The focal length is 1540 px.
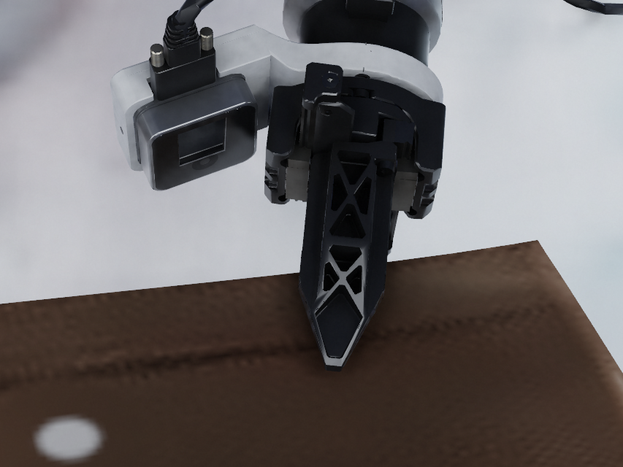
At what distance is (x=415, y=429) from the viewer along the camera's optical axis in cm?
50.6

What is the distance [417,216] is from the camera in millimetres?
562

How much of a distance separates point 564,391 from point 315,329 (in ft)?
0.28

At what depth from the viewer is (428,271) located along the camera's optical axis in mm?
531

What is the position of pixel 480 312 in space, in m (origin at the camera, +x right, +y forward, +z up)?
(0.058, 0.526, -0.027)

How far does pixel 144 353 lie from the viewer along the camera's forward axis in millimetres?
523

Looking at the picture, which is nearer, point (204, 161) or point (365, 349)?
point (365, 349)

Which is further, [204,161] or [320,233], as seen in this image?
[204,161]

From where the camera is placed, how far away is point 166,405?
1.689 feet

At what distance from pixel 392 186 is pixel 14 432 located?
0.15 meters

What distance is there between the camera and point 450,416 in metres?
0.51

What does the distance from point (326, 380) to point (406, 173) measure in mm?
78

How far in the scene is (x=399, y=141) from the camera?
1.734 ft

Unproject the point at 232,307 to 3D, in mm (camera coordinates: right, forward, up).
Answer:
(-27, 527, -25)

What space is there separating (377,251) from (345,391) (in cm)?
4.8

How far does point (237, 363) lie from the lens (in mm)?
520

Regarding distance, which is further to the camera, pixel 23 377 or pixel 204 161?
pixel 204 161

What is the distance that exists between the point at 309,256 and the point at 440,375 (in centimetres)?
5.9

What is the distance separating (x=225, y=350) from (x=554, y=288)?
0.378 ft

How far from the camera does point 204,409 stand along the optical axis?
513 mm

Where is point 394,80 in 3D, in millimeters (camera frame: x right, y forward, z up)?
(29, 538, 54)
